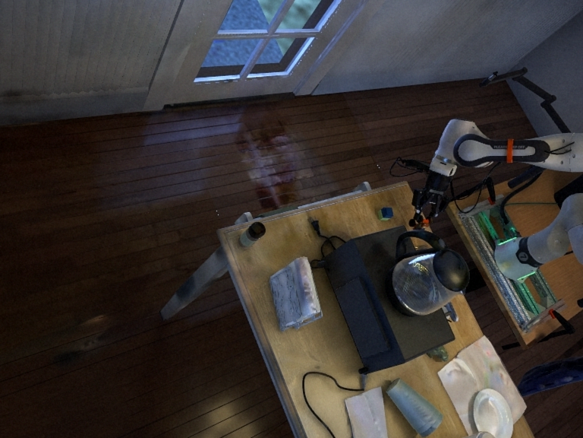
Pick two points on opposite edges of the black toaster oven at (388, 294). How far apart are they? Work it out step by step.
Physical span ≈ 35.5 cm
Opposite edges: (365, 235), (413, 358)
Span in the image = √((413 − 365)² + (358 − 235)²) = 132 px
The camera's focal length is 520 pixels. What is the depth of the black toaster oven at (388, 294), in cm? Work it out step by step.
Depth = focal length × physical span ÷ span in the image = 520 × 35.5 ÷ 132 = 139.8 cm
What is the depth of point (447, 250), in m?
1.31
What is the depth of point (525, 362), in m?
3.10
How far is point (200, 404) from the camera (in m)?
2.17
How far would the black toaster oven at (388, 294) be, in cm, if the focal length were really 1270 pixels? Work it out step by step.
Depth = focal length × physical span ÷ span in the image = 1270 × 35.5 ÷ 132 = 341.6 cm
